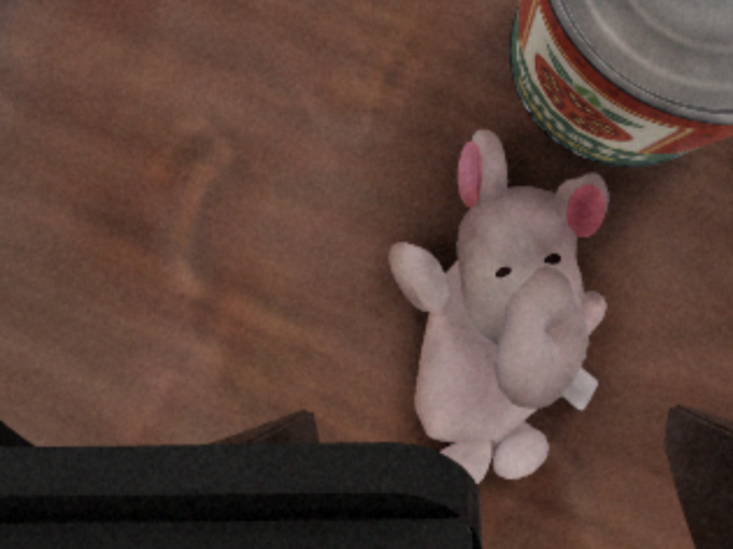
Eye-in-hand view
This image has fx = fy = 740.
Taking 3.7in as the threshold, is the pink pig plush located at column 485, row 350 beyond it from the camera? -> Yes
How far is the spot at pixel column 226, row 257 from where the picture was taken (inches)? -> 8in
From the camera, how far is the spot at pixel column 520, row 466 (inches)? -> 7in
